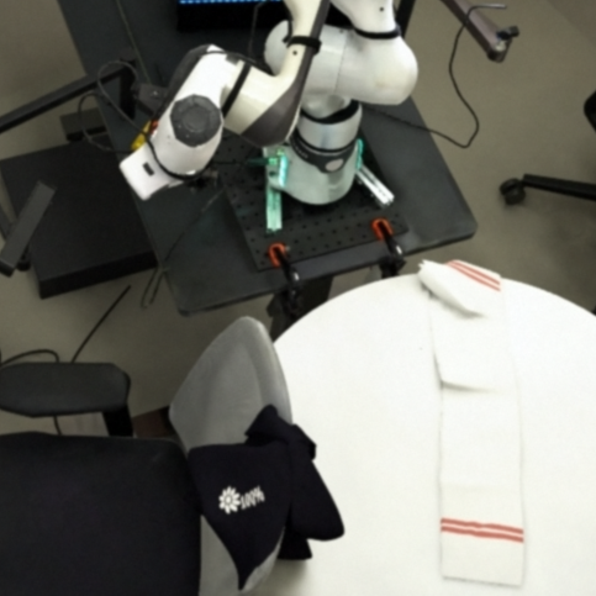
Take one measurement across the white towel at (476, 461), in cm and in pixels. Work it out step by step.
Real size ~ 59.9 cm
Endpoints: (461, 261), (486, 582)
Size in pixels = sqrt((486 - 461)**2 + (582 - 261)**2) = 322 px
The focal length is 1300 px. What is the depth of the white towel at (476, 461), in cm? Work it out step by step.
Depth = focal length * real size / size in pixels = 1300 * 59.9 / 322 = 241.8 cm
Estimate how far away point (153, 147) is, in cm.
186.6
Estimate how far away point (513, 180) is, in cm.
344.6
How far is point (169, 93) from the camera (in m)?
1.773
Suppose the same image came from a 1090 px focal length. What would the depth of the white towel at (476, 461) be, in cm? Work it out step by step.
Depth = focal length * real size / size in pixels = 1090 * 59.9 / 322 = 202.8 cm
